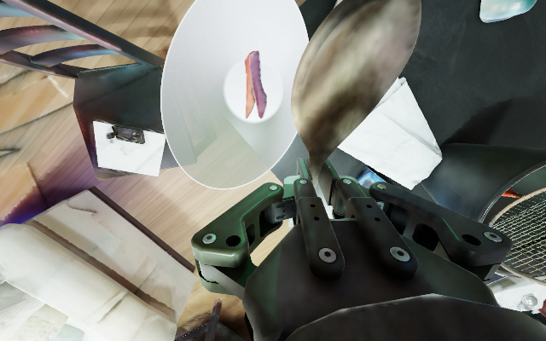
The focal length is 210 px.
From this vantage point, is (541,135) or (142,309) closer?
(541,135)

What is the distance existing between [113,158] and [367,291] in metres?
1.175

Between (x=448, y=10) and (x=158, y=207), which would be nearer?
(x=448, y=10)

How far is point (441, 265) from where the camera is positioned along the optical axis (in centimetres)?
7.6

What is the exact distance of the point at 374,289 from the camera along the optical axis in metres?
0.068

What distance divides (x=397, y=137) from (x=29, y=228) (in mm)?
1691

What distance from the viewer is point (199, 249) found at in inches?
3.19

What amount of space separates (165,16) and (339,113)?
1.432m

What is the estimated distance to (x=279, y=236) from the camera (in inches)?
66.14

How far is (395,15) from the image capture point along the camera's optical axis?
0.214 ft

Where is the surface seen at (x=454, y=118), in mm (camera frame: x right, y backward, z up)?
(513, -590, 146)

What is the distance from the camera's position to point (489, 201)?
0.384 m

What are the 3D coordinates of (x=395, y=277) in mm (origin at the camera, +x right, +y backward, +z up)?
(41, -70, -36)

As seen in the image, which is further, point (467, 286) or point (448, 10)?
point (448, 10)

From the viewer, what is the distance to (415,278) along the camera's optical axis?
0.071 m

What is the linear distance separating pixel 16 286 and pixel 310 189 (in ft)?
5.457

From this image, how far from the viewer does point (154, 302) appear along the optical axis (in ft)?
4.450
